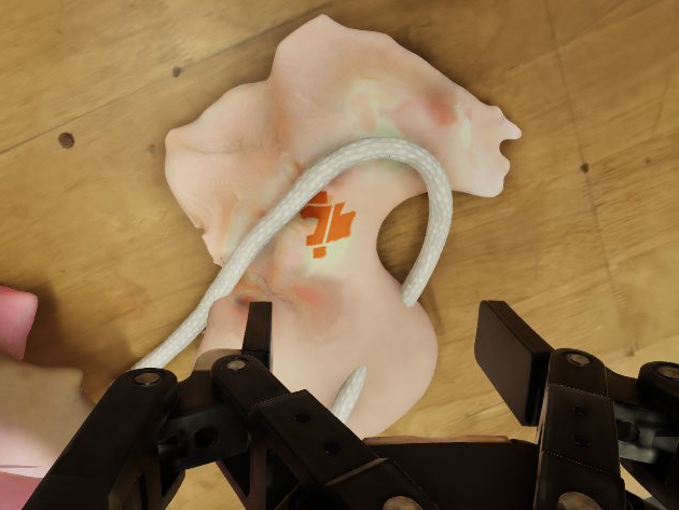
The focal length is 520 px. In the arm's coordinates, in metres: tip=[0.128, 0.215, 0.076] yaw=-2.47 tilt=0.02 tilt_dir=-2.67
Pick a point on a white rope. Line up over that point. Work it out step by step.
White rope: pixel (310, 178)
Spot straight below the gripper: (334, 221)
Offset right in the picture: about -0.014 m
Offset up in the picture: about 0.025 m
Picture right, in the arm's axes = (cos(yaw), sin(yaw)) = (cos(-2.47), sin(-2.47)) = (-0.783, -0.622)
Picture up, in the arm's axes = (-sin(yaw), cos(yaw)) = (0.622, -0.783)
Move = offset right * picture right + offset up * picture up = -0.014 * (-0.783, -0.622) + 0.025 * (0.622, -0.783) = (0.027, -0.011) m
New position = tip + move = (0.128, 0.215) + (0.027, -0.011) = (0.155, 0.204) m
Distance to move = sqrt(0.027^2 + (-0.011)^2) = 0.029 m
Already lined up (within 0.02 m)? 0.029 >= 0.02, so no
